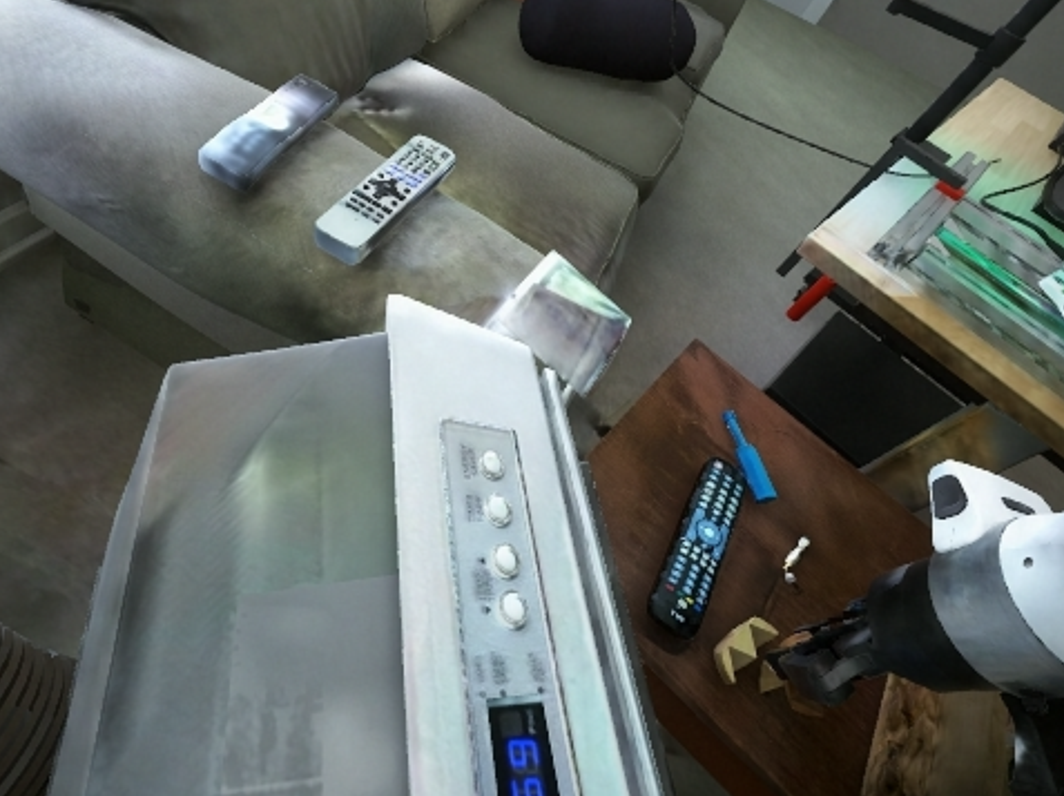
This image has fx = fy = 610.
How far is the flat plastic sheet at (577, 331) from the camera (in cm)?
57.9
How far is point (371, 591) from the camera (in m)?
0.27
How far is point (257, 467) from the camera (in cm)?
31.2
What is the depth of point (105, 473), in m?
1.06
